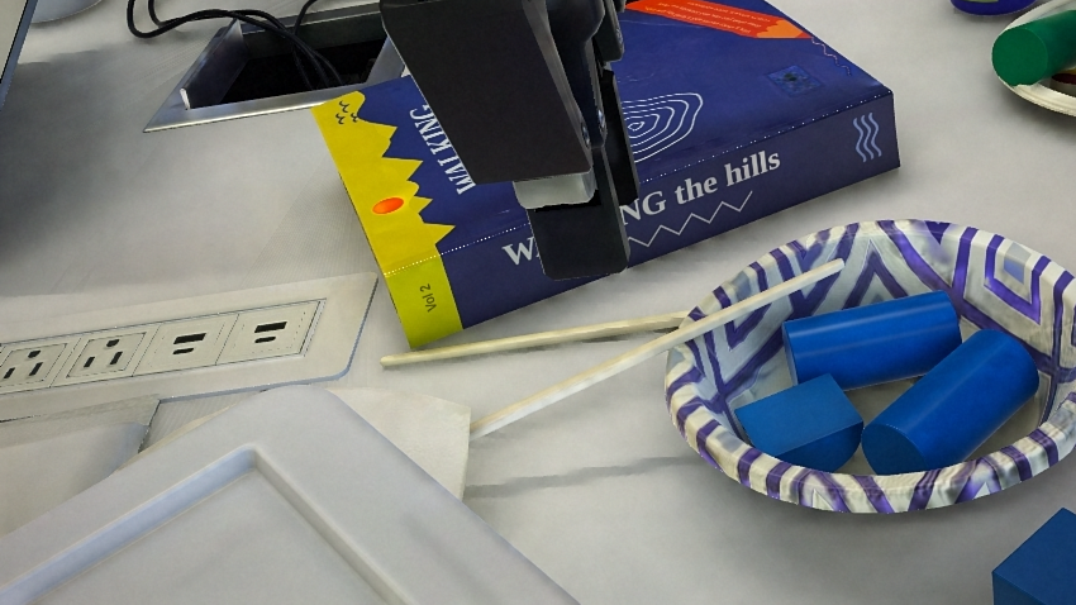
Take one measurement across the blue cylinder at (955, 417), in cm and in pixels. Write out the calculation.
True span ≈ 2.9 cm
Edges: (921, 377), (979, 445)
Span in pixels = √((979 − 921)² + (445 − 377)²) = 89 px
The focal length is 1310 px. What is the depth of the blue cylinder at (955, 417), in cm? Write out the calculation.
Depth = focal length × true span ÷ span in pixels = 1310 × 2.9 ÷ 89 = 42.7 cm
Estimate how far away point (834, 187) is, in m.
0.604
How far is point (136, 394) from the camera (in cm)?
56.0
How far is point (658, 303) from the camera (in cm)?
55.4
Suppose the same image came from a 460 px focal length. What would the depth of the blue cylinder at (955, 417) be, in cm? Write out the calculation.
Depth = focal length × true span ÷ span in pixels = 460 × 2.9 ÷ 89 = 15.0 cm
